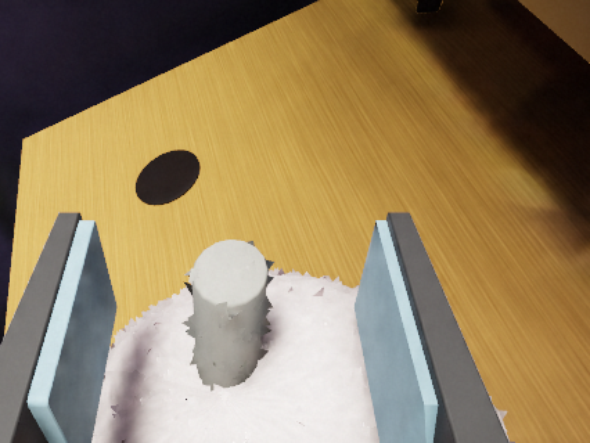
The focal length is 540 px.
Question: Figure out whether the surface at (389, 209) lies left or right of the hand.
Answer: right

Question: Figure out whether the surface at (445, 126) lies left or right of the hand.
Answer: right

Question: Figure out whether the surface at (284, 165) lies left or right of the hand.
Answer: right

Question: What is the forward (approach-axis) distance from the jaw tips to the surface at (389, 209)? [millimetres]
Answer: 180 millimetres

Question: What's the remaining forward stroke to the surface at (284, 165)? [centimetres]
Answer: 24.6 centimetres

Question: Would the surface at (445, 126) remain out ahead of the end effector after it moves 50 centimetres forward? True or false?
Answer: false

